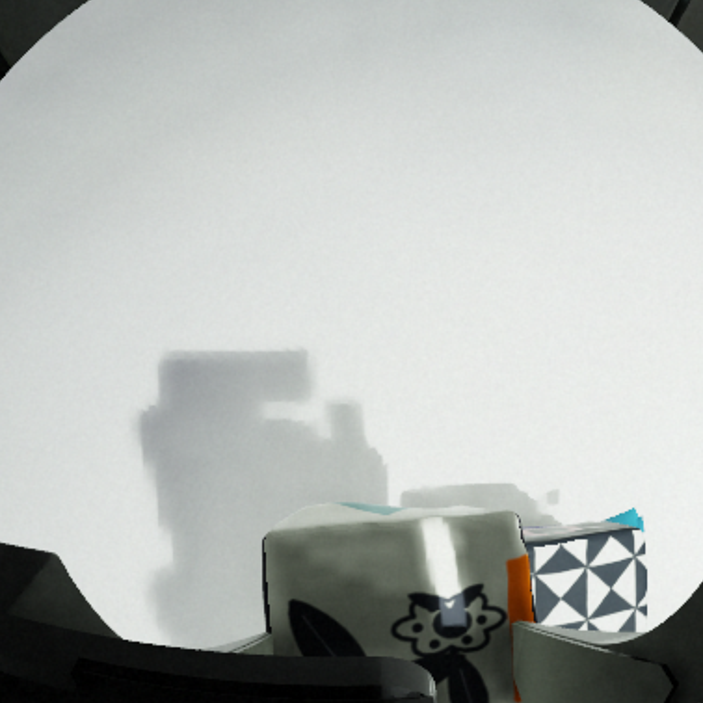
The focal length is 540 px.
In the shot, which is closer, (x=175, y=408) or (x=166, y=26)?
(x=175, y=408)

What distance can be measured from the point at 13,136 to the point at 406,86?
1.430 feet

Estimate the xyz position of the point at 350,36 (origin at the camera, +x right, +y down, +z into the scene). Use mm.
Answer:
(-3, -334, 502)

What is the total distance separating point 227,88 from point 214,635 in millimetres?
492

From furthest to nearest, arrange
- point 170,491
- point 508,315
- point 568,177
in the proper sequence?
point 568,177, point 508,315, point 170,491

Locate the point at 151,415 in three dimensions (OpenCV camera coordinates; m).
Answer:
(-0.155, 0.052, 0.397)

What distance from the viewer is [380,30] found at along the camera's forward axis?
504mm

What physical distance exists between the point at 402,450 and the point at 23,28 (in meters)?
1.125

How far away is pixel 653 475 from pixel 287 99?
1.546ft

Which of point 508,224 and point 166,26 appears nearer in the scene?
point 508,224

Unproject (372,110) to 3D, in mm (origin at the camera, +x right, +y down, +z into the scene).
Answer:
(19, -227, 471)

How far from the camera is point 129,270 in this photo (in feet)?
1.416

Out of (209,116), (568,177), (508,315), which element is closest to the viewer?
(508,315)

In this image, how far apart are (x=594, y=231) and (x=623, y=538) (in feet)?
0.996

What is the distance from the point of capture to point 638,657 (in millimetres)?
68

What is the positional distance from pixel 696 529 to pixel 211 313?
0.432 m

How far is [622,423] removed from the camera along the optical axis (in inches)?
15.13

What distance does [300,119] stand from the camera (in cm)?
47.0

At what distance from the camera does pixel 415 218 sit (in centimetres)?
43.7

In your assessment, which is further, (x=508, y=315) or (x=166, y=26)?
(x=166, y=26)

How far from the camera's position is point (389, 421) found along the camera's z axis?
15.44 inches

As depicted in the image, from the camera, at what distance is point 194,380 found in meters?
0.404

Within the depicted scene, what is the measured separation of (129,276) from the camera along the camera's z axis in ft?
1.411
